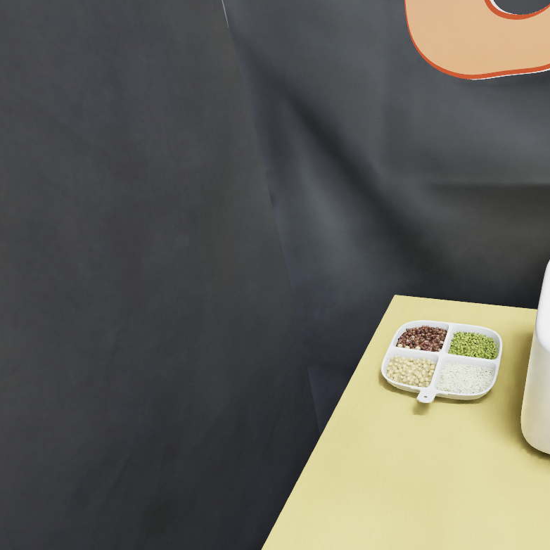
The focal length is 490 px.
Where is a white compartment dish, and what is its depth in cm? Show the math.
Position in the image: (406, 363)
Edges: (384, 357), (498, 369)
Size in the image = √((498 - 384)² + (369 - 357)²) = 115 px
Real size ≈ 16.2 cm
Distance from the camera = focal length · real size / size in the image = 490 · 16.2 / 115 = 69.0 cm
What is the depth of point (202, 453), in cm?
81.8
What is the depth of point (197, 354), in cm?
76.0
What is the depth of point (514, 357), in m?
0.727
